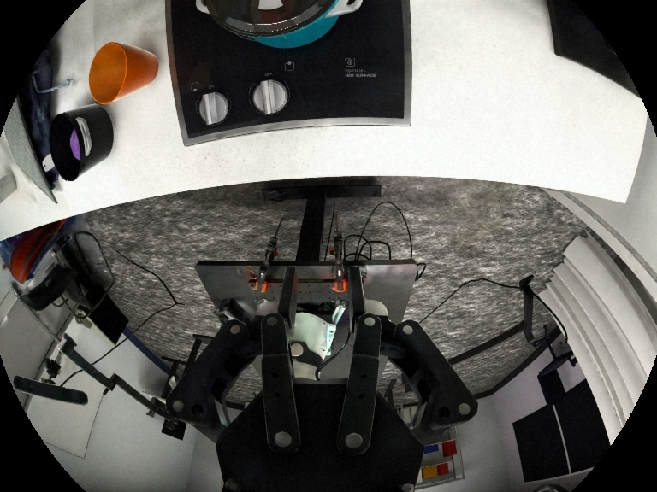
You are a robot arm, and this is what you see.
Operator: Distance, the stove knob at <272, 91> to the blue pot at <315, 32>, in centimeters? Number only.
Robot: 9
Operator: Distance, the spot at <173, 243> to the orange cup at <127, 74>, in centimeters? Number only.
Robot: 164
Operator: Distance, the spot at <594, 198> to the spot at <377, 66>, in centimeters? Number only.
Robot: 84
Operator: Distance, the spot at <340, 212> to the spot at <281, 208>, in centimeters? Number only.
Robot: 33
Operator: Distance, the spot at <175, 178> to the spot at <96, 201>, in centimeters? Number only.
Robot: 25
